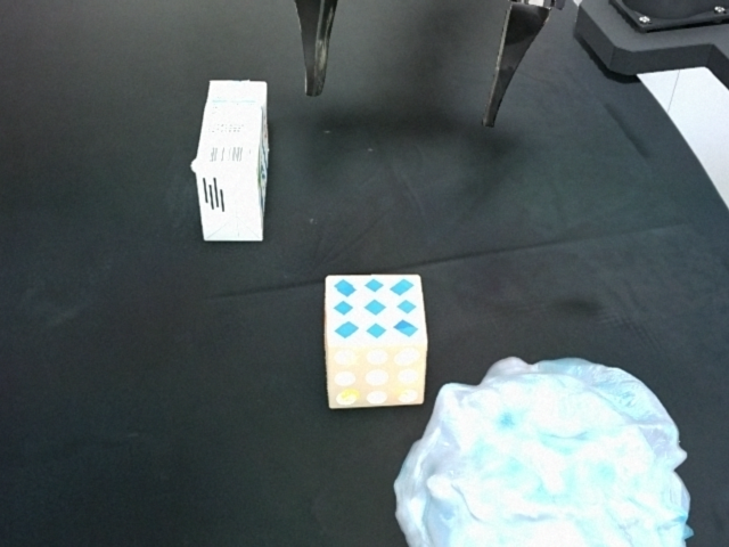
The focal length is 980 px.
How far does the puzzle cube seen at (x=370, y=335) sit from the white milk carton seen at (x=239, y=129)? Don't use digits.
twenty centimetres

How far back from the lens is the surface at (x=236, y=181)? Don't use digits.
sixty-five centimetres

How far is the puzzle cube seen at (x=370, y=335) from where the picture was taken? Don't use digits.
fifty-five centimetres

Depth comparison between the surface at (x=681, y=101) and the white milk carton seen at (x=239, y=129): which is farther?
the surface at (x=681, y=101)

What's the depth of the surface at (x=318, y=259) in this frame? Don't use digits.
sixty-seven centimetres

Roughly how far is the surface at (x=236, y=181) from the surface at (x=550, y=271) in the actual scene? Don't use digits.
twenty-two centimetres

